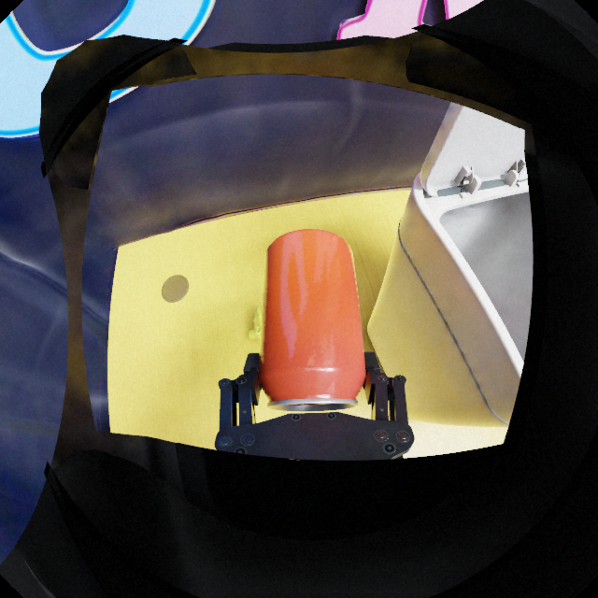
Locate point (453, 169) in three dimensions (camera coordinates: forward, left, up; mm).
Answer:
(182, -122, 103)

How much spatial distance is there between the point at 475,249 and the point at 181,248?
1.750 ft

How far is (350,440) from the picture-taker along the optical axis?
110mm

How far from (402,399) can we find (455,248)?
10.2 centimetres

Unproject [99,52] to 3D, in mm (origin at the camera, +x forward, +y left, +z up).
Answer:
(8, 10, 13)

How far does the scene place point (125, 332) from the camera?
1.500ft

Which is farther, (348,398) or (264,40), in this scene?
(264,40)

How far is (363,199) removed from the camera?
0.569 meters

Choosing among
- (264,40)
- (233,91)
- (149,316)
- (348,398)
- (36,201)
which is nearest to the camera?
(348,398)

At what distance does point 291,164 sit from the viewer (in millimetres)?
429

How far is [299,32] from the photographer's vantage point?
19.7cm

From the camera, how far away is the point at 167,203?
0.457m

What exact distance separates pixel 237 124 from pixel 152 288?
34.4cm

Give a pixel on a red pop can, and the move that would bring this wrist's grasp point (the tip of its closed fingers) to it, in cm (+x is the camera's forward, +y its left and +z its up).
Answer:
[321, 327], offset (-3.1, -0.4, 2.4)

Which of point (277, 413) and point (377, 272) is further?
point (377, 272)

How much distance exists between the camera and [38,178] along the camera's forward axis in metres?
0.252

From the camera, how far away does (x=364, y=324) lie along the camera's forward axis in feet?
1.482

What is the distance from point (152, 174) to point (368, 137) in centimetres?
33.9
